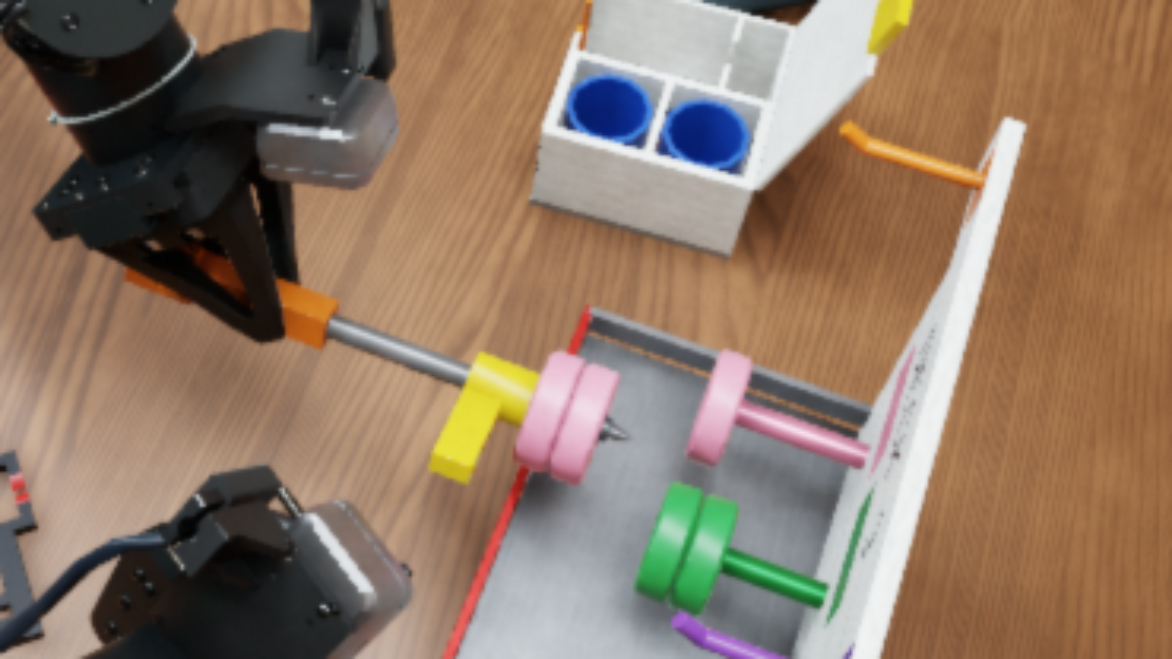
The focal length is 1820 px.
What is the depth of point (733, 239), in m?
0.914
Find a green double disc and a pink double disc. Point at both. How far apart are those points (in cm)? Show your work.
Green double disc: at (679, 502), depth ≈ 69.5 cm
Pink double disc: at (584, 419), depth ≈ 68.3 cm
Difference in the image plane ≈ 4.9 cm
Depth difference = 69.5 - 68.3 = 1.2 cm
Straight-line distance = √(difference in the image plane² + depth difference²) = √(4.9² + 1.2²) = 5.0 cm
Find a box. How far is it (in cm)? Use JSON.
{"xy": [666, 55], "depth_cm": 97.4}
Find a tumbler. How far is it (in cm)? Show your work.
Location: (707, 147)
Edge pixels: (665, 122), (747, 144)
Span in the image = √((747 - 665)² + (144 - 122)²) = 85 px
Real span ≈ 4.2 cm
Depth = focal length · real span / span in the image = 1820 · 4.2 / 85 = 89.9 cm
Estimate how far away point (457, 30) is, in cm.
100.6
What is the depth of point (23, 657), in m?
0.816
